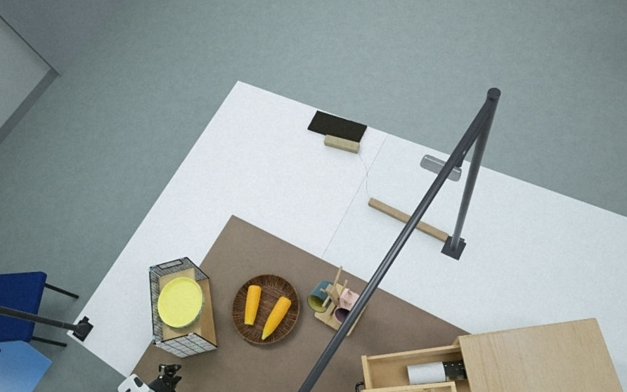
In this photo, does the yellow corn at (x=281, y=308) lie less than 1m from the point the shot was taken from? True or false? False
Could you figure out which of the beige rectangular block at (x=336, y=142) and the white cylinder bottle at (x=453, y=367) is farther away? Answer in a sentence. The beige rectangular block is farther.
distance from camera to the yellow plate at (x=183, y=298)? Tell me briefly. Estimated at 1.77m.
Distance, the point at (x=370, y=196) to the yellow plate at (x=183, y=298)? Answer in a sentence. It's about 0.87m.
At what distance from the camera does the point at (x=370, y=196) appear? Answer in a sentence. The point at (x=370, y=196) sits about 2.02m away.
What's the z-distance of the point at (x=103, y=285) from the camera? Tell me briefly. Depth: 2.06m.
From this vantage point, how far off is the point at (x=214, y=360)? Tell me briefly. 1.84m.
what is distance between the white cylinder bottle at (x=453, y=367) and the beige rectangular block at (x=336, y=142)
Tell me briefly. Looks like 1.08m.
